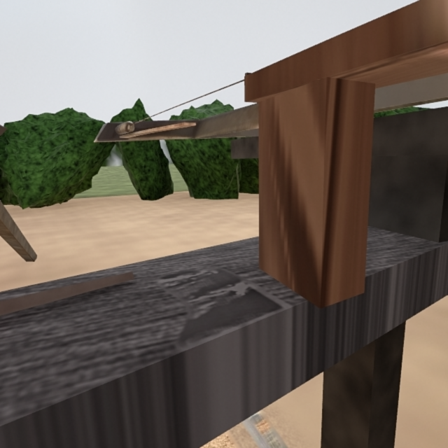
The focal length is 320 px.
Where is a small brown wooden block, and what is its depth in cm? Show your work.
Position in the image: (327, 252)
Edge pixels: (346, 31), (346, 299)
Size in the image = 299 - 31 = 268 px
True size: about 15.2 cm
Distance = focal length * true size / size in the image = 320 * 15.2 / 268 = 18.1 cm
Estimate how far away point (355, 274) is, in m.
0.208
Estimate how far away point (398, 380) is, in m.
0.424
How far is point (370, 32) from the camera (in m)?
0.145
